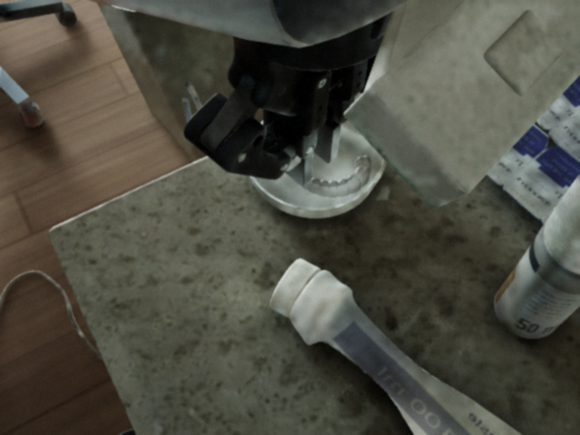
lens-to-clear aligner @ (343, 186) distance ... 0.380m
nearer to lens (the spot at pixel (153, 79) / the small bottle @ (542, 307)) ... the small bottle @ (542, 307)
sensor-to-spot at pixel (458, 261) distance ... 0.369m
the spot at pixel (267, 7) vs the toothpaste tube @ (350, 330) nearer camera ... the spot at pixel (267, 7)
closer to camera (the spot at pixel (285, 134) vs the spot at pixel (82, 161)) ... the spot at pixel (285, 134)
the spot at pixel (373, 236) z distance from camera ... 0.377m
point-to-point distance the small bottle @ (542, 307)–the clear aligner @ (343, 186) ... 0.127m
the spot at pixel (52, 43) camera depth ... 1.676m
